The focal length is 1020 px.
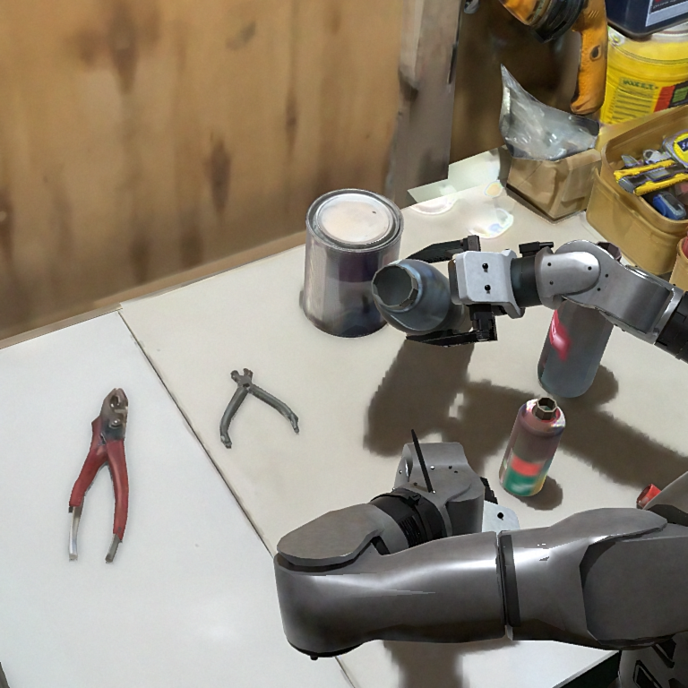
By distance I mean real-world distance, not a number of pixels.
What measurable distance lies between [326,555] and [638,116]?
37.39 inches

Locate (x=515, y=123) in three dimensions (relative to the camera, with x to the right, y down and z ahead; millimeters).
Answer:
(220, -284, 1311)

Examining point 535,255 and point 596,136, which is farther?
point 596,136

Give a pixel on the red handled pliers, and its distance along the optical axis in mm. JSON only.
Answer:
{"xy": [111, 416], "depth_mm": 1075}

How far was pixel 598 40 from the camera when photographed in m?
1.308

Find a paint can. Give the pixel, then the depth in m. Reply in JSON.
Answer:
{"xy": [342, 304], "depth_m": 1.146}

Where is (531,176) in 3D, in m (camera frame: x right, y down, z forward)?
(0.245, -0.219, 1.330)

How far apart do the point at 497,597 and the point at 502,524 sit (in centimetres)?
27.5

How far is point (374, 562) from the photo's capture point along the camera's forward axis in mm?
642

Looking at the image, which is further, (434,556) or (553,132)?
(553,132)

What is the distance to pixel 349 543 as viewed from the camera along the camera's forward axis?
653 mm

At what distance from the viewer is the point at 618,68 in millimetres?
1345

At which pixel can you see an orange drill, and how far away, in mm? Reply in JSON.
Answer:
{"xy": [589, 17], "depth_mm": 1276}

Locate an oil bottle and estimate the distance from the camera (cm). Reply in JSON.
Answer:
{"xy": [546, 425], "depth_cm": 97.0}

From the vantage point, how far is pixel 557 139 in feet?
4.348

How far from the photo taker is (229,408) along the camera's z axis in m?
1.093

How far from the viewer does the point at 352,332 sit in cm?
117.9

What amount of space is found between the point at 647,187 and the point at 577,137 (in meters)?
0.145

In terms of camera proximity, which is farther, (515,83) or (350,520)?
(515,83)

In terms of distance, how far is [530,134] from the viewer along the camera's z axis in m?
1.310

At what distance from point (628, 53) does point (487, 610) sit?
0.946 m
